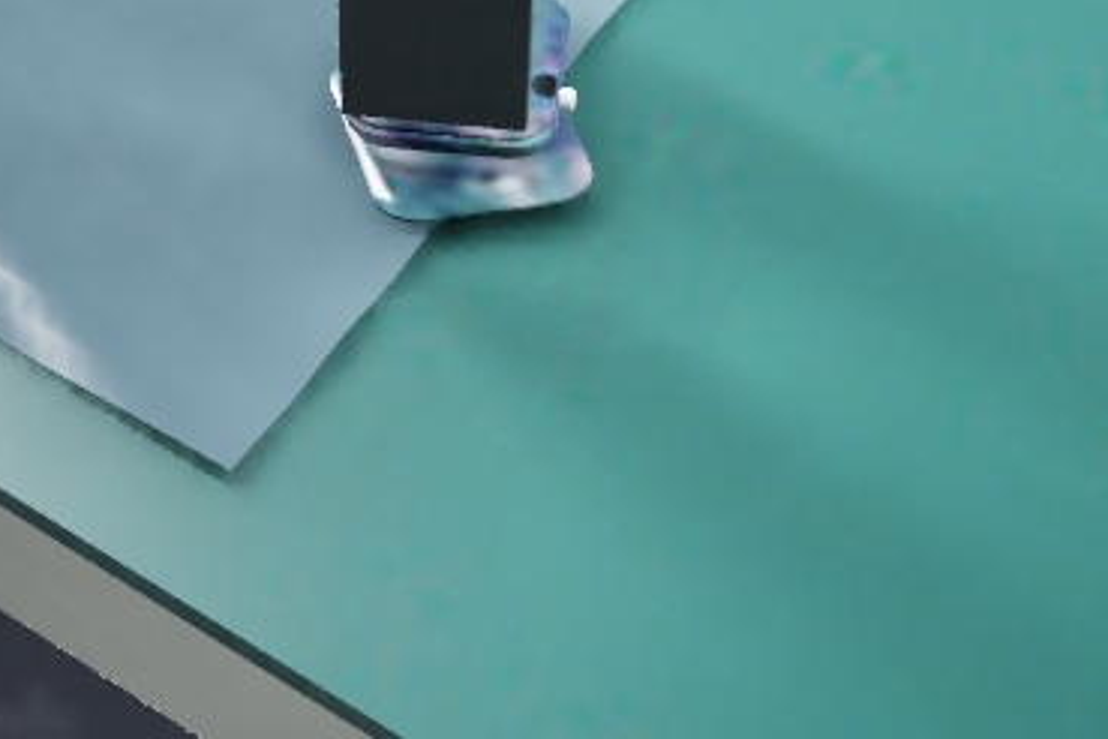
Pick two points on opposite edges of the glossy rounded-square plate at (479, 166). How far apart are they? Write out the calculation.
Real size ≈ 3.9 cm
Edges: (361, 166), (590, 166)
Size in pixels = 590 − 361 = 229 px
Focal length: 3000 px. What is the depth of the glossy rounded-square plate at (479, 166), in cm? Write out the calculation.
Depth = focal length × real size / size in pixels = 3000 × 3.9 / 229 = 51.1 cm
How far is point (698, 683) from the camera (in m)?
0.426
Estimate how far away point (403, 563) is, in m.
0.440
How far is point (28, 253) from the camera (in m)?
0.484
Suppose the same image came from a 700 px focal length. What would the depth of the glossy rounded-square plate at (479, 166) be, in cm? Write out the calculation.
Depth = focal length × real size / size in pixels = 700 × 3.9 / 229 = 11.9 cm
